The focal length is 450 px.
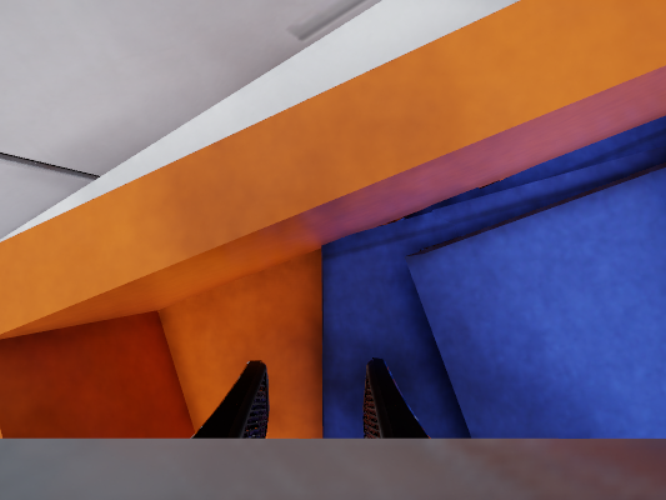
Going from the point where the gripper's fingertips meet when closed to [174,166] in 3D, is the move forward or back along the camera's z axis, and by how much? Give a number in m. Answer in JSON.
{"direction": "back", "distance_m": 0.040}

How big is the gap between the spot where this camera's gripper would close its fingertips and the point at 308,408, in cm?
3.4

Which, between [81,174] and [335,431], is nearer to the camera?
[335,431]

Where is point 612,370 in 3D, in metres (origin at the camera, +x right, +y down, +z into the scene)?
(0.081, 0.035, 0.130)

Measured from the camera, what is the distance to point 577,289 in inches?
5.19

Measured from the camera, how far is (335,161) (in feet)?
0.30

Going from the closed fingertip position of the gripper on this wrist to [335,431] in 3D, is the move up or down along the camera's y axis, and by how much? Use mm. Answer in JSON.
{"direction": "down", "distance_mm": 24}

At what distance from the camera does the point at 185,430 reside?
17.5 cm

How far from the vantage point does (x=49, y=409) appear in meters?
0.12

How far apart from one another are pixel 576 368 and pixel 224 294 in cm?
12.5

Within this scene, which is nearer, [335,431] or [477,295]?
[477,295]

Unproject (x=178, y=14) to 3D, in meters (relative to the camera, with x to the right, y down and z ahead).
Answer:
(-0.047, -0.072, 0.137)

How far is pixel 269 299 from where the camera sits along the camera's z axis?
0.570 ft

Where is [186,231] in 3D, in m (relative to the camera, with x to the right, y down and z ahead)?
(-0.033, -0.004, 0.100)

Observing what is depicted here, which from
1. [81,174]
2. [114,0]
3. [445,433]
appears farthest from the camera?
[81,174]

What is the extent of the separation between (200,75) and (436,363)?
13.6cm

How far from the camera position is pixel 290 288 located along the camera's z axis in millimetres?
172

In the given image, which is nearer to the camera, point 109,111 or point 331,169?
point 331,169

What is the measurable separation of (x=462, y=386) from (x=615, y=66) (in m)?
0.10

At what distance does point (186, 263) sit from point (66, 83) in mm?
85

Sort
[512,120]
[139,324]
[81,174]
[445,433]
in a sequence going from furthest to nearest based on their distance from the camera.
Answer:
[81,174]
[139,324]
[445,433]
[512,120]

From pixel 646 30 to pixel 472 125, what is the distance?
33mm

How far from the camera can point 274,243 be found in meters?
0.12

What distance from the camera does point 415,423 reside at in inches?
4.24

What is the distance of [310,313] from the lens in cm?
17.0

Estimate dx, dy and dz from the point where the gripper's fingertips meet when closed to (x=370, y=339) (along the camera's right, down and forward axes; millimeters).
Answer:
(18, -10, 15)

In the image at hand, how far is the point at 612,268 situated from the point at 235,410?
0.11 m
